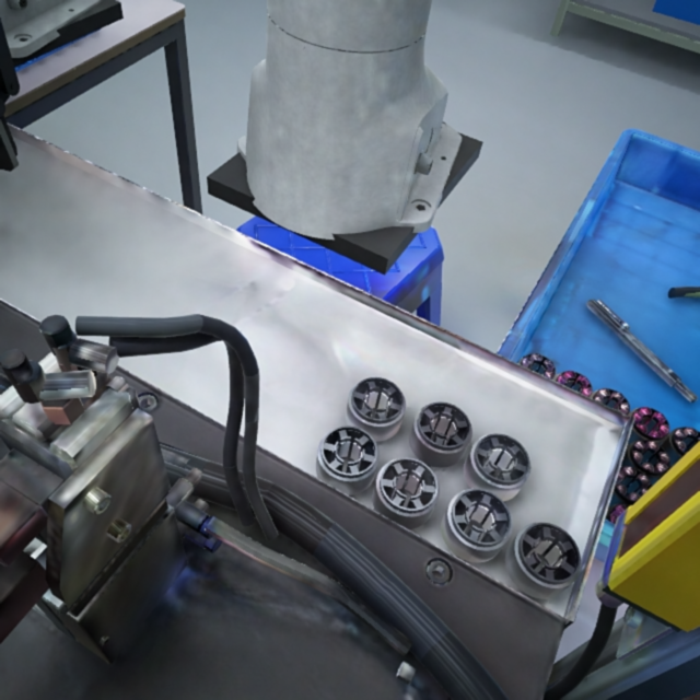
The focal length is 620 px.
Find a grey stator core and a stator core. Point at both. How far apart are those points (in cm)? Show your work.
Grey stator core: at (457, 522), depth ≈ 33.2 cm
Stator core: at (365, 468), depth ≈ 35.7 cm
Offset across the image ≈ 5.4 cm
Depth offset = 35.7 - 33.2 = 2.5 cm
Distance = √(offset across the image² + depth offset²) = √(5.4² + 2.5²) = 6.0 cm
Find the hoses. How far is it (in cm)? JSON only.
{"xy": [248, 357], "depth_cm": 22.5}
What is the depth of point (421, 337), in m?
0.443
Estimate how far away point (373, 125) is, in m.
0.431
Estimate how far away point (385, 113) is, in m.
0.428
